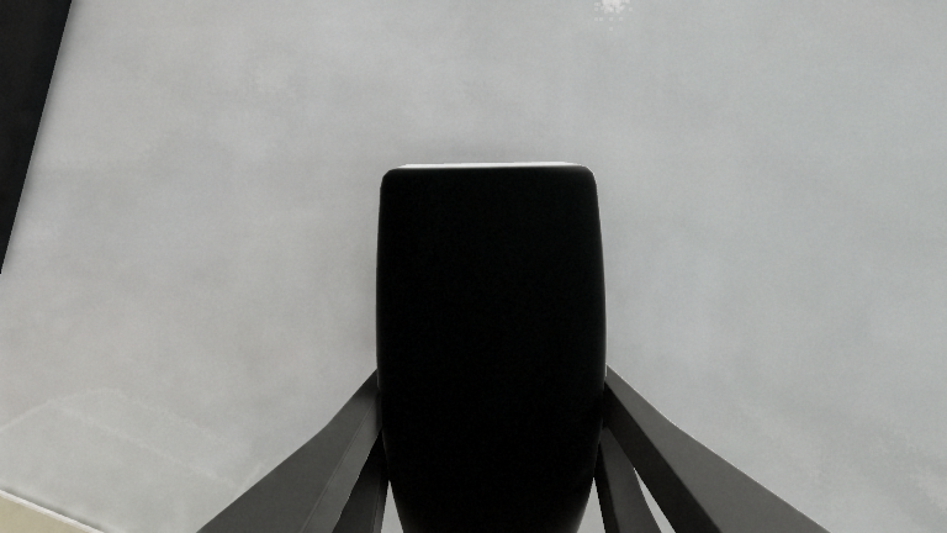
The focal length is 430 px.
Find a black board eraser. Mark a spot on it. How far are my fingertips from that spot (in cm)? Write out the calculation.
Where the fingertips would meet: at (489, 375), depth ≈ 12.0 cm
Black board eraser: at (476, 242), depth ≈ 8.9 cm
Ahead = object depth − fingertip depth = 8.9 − 12.0 = -3.1 cm
Right of the fingertips ≈ -0.4 cm
Down from the fingertips ≈ -3.5 cm
Distance = √(ahead² + right² + down²) = √((-3.1)² + (-0.4)² + (-3.5)²) = 4.7 cm
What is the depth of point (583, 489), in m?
0.107
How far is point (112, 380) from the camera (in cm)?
18.4
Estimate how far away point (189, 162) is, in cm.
16.0
